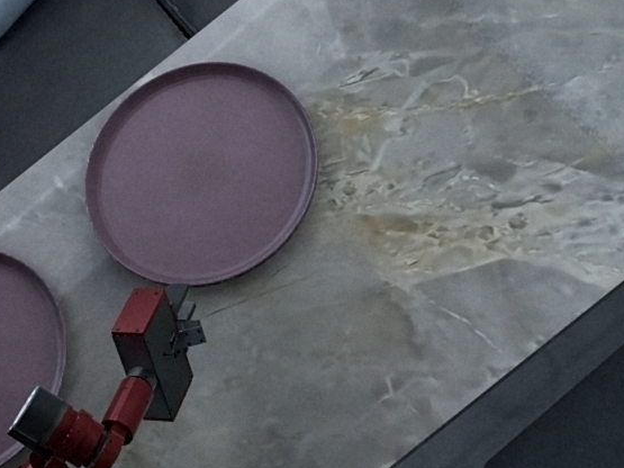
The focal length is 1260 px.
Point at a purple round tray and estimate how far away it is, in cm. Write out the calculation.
Pixel: (231, 140)
Edge pixels: (100, 241), (302, 106)
Apparent size = √((302 - 100)² + (241 - 106)²) = 243 px
Actual size ≈ 35.2 cm
Distance from the camera = focal length · actual size / apparent size = 1260 · 35.2 / 243 = 182.5 cm
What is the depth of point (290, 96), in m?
1.819
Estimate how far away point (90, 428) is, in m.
1.435
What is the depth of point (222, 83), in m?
1.880
